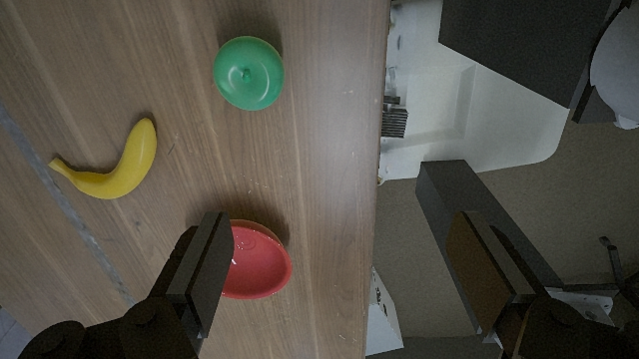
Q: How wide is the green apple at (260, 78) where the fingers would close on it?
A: approx. 2.6 in
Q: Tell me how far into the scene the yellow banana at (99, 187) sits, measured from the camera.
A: approx. 15.6 in
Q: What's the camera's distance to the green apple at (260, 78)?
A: approx. 11.1 in
